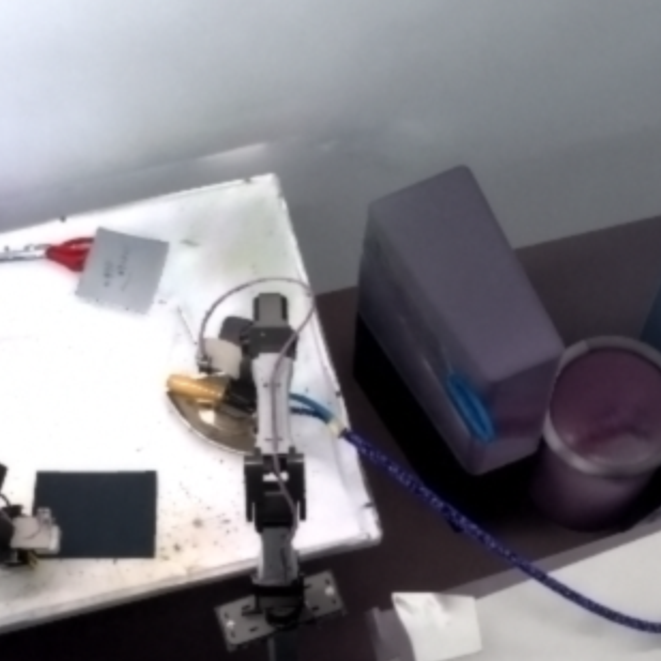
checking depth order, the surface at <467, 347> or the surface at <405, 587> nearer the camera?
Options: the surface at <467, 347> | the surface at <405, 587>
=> the surface at <467, 347>
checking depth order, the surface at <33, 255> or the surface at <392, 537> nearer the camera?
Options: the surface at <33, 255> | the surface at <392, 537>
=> the surface at <33, 255>
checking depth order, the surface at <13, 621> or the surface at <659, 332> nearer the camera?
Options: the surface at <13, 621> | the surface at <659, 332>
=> the surface at <13, 621>
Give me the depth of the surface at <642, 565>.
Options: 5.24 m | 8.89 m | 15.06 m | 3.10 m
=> 3.10 m
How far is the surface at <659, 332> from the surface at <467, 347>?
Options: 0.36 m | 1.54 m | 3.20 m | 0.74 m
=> 0.74 m
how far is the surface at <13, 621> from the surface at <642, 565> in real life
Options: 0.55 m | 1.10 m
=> 1.10 m
